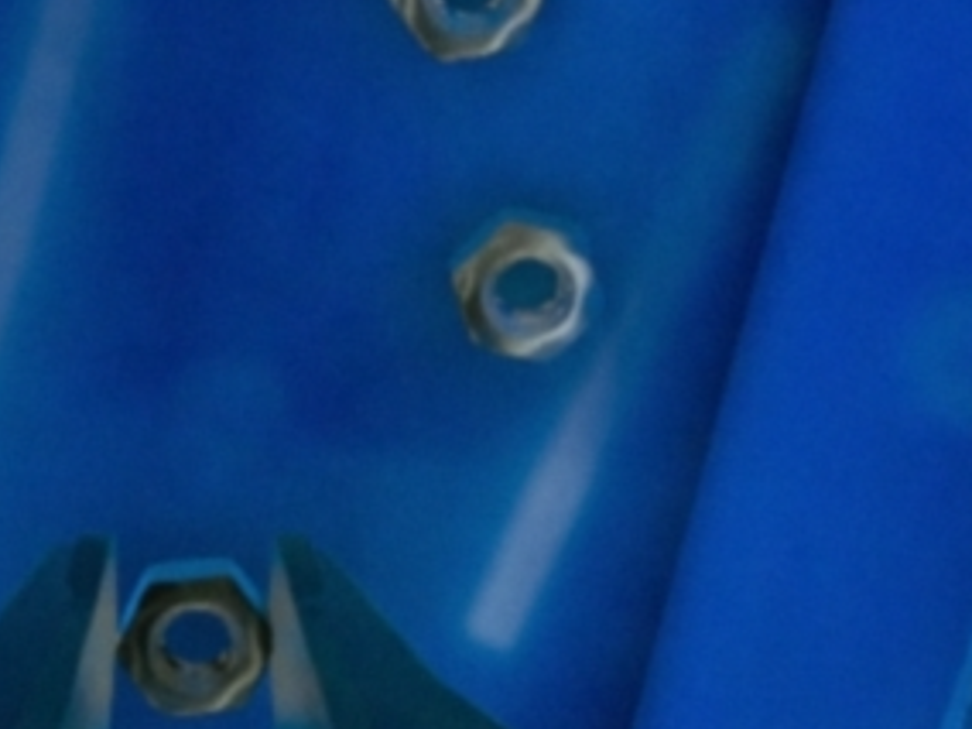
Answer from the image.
**How close are the fingertips to the silver ring shaped nut at [484, 313], distance-wise?
[A] 0.034 m
[B] 0.062 m**
A

